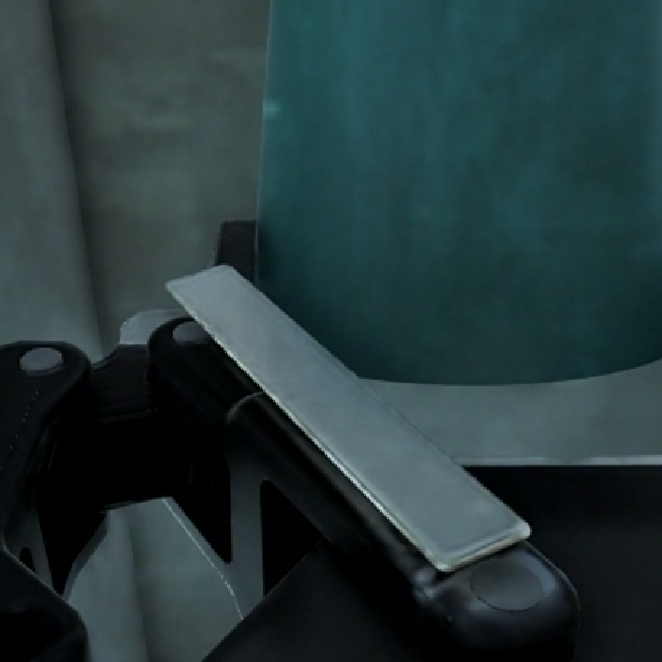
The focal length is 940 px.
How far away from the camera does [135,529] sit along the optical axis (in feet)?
0.849

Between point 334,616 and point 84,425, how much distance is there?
44 millimetres

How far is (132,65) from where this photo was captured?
8.78 inches

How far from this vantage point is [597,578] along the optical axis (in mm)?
86

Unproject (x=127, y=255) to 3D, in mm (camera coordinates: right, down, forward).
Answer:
(-52, -19, 236)

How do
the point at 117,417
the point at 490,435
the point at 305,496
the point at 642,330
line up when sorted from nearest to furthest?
the point at 305,496 → the point at 117,417 → the point at 642,330 → the point at 490,435

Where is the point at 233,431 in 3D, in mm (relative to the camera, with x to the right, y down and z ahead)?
(-11, 11, 101)

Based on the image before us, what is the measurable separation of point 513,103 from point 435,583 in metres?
0.073

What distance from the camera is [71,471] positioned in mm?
114

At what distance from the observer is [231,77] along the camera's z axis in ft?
0.732

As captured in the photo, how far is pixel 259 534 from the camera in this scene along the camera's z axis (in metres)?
0.102

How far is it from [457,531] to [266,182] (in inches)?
3.42

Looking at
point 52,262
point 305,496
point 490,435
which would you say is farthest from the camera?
point 490,435

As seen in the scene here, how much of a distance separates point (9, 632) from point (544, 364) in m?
0.081

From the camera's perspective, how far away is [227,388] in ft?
0.352

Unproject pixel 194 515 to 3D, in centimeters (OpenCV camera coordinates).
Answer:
(-1.8, 2.4, 12.1)

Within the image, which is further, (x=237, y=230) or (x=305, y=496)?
(x=237, y=230)

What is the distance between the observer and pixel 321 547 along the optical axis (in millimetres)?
91

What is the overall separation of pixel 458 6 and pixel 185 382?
0.062 metres

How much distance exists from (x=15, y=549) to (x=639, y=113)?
0.101m

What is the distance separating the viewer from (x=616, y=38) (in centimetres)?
13.0

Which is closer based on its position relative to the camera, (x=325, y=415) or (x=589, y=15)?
(x=325, y=415)

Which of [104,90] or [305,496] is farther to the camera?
[104,90]
